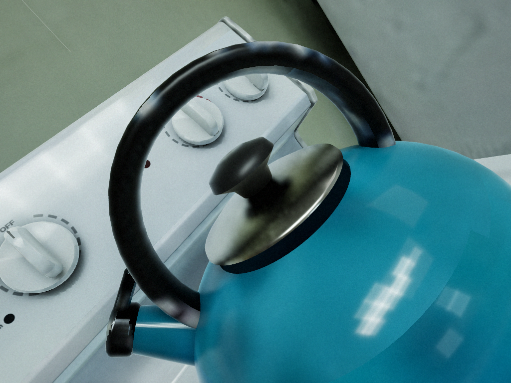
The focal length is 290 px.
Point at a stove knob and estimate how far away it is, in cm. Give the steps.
Pixel: (37, 263)
Edges: (39, 222), (39, 292)
Apparent size = 292 - 222 = 70 px
True size ≈ 4.8 cm
Distance = focal length × true size / apparent size = 290 × 4.8 / 70 = 19.9 cm
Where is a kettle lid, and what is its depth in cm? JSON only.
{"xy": [293, 186], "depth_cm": 13.3}
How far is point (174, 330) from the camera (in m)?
0.154
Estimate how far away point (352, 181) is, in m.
0.132
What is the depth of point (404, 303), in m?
0.092
